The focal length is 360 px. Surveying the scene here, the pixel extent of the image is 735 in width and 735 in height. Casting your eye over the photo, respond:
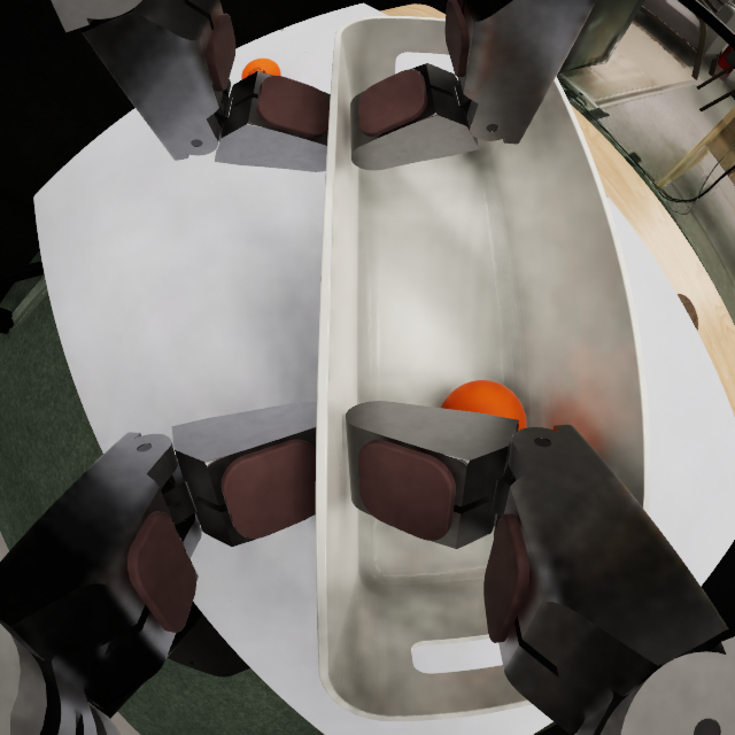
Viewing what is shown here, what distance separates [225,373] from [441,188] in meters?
0.19

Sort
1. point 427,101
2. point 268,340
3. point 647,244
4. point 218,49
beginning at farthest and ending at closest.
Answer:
point 647,244 → point 268,340 → point 427,101 → point 218,49

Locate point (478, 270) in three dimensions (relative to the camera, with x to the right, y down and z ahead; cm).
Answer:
(6.0, -5.3, 18.6)

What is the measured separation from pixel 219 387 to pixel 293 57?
365 millimetres

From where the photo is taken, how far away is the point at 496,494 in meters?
0.09

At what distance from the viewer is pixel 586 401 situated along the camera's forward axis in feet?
0.38

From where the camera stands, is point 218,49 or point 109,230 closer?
point 218,49

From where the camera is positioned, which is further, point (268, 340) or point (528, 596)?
point (268, 340)

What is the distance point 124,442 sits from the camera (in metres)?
0.09

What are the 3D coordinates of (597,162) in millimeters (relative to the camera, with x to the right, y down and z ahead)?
(252, -224, 294)

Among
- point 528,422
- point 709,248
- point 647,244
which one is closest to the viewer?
point 528,422

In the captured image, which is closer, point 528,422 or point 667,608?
point 667,608

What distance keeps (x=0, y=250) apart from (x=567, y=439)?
5.421 ft

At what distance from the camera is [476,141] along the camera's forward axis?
0.12 metres

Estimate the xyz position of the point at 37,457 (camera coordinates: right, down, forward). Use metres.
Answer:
(-1.203, 0.328, 0.897)

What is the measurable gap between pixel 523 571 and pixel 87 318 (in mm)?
350

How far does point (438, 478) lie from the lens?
3.51 inches

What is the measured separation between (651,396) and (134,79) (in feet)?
1.23

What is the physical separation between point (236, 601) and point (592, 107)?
76.53 inches

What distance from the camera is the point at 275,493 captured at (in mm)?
100

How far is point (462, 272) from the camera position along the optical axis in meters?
0.19

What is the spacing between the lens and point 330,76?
0.29 m

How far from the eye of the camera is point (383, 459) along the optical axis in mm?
99
